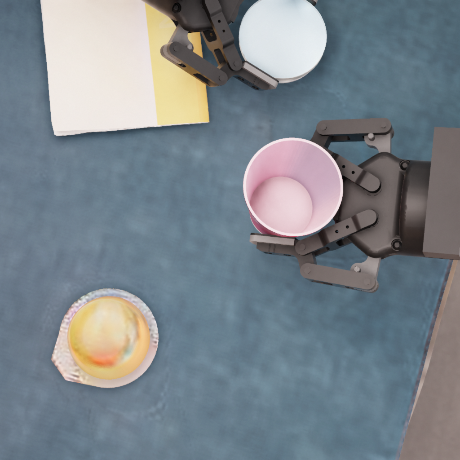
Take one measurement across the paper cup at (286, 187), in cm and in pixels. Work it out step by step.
True span ≈ 7.6 cm
Endpoints: (243, 187), (343, 187)
Span in pixels = 343 - 243 = 100 px
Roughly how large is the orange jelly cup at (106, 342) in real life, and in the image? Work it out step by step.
True span ≈ 9.0 cm
Endpoints: (94, 386), (122, 290)
Span in pixels = √((122 - 94)² + (386 - 290)²) = 100 px
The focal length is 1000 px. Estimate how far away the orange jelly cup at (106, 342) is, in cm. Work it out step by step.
Depth = focal length × true span / span in pixels = 1000 × 9.0 / 100 = 90.0 cm
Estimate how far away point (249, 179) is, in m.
0.791
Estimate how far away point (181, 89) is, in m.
0.955
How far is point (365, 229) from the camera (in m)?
0.780
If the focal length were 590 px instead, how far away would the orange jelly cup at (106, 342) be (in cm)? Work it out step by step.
Depth = focal length × true span / span in pixels = 590 × 9.0 / 100 = 53.1 cm
